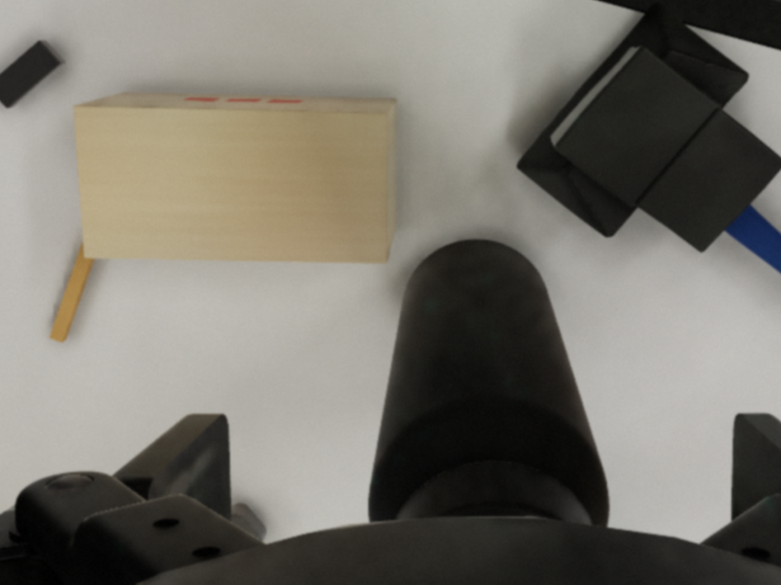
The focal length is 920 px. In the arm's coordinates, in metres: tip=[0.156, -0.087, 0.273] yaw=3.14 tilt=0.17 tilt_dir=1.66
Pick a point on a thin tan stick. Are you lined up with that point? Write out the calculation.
Thin tan stick: pixel (75, 288)
Going straight down, the gripper lands at: (466, 170)
Offset right in the image: about -0.195 m
Offset up in the image: about -0.058 m
Image right, in the arm's axes = (cos(yaw), sin(yaw)) = (cos(3.14), sin(3.14)) = (-1.000, 0.002)
Image up, in the arm's axes = (-sin(yaw), cos(yaw)) = (-0.002, -1.000)
Move = offset right * image right + offset up * image up = -0.195 * (-1.000, 0.002) + (-0.058) * (-0.002, -1.000) = (0.195, 0.058) m
Target = tip + move = (0.156, -0.087) + (0.195, 0.058) = (0.351, -0.029) m
Distance to move = sqrt(0.195^2 + 0.058^2) = 0.203 m
Lined up (within 0.02 m)? 0.203 >= 0.02, so no
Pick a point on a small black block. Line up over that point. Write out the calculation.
Small black block: pixel (29, 64)
Going straight down, the gripper lands at: (466, 170)
Offset right in the image: about -0.205 m
Offset up in the image: about 0.053 m
Image right, in the arm's axes = (cos(yaw), sin(yaw)) = (cos(3.14), sin(3.14)) = (-1.000, 0.002)
Image up, in the arm's axes = (-sin(yaw), cos(yaw)) = (-0.002, -1.000)
Move = offset right * image right + offset up * image up = -0.205 * (-1.000, 0.002) + 0.053 * (-0.002, -1.000) = (0.205, -0.053) m
Target = tip + move = (0.156, -0.087) + (0.205, -0.053) = (0.361, -0.140) m
Distance to move = sqrt(0.205^2 + (-0.053)^2) = 0.212 m
Lined up before the move (within 0.02 m)? 0.212 >= 0.02, so no
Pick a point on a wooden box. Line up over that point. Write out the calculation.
Wooden box: pixel (219, 192)
Going straight down, the gripper lands at: (466, 170)
Offset right in the image: about -0.107 m
Offset up in the image: about 0.001 m
Image right, in the arm's axes = (cos(yaw), sin(yaw)) = (cos(3.14), sin(3.14)) = (-1.000, 0.002)
Image up, in the arm's axes = (-sin(yaw), cos(yaw)) = (-0.002, -1.000)
Move = offset right * image right + offset up * image up = -0.107 * (-1.000, 0.002) + 0.001 * (-0.002, -1.000) = (0.107, -0.001) m
Target = tip + move = (0.156, -0.087) + (0.107, -0.001) = (0.263, -0.088) m
Distance to move = sqrt(0.107^2 + (-0.001)^2) = 0.107 m
Lined up before the move (within 0.02 m)? 0.107 >= 0.02, so no
